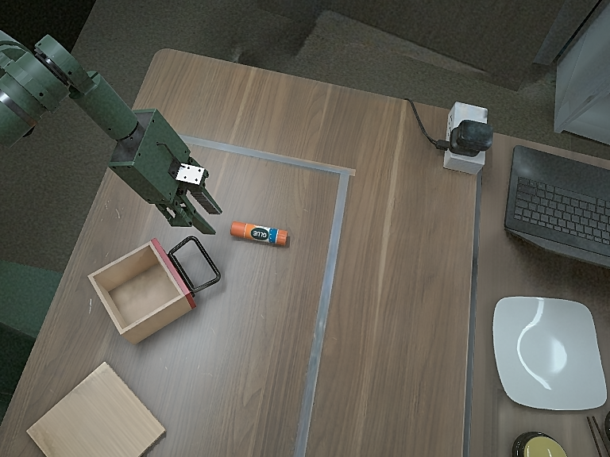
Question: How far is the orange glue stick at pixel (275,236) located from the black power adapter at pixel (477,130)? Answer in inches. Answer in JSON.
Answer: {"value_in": 17.3}

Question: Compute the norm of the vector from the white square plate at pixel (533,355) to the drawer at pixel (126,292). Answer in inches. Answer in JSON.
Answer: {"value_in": 30.0}

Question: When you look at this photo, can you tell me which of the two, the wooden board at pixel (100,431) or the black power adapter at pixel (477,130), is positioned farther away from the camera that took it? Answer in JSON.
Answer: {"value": "black power adapter"}

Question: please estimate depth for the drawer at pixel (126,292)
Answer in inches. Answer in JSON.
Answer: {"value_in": 34.5}

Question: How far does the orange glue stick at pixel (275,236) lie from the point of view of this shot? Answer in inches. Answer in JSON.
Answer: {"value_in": 36.1}

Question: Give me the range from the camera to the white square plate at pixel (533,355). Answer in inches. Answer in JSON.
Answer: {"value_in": 37.1}

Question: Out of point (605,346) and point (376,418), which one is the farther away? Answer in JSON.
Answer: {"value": "point (605,346)"}

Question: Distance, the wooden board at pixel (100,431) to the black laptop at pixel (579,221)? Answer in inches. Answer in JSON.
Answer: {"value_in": 39.6}

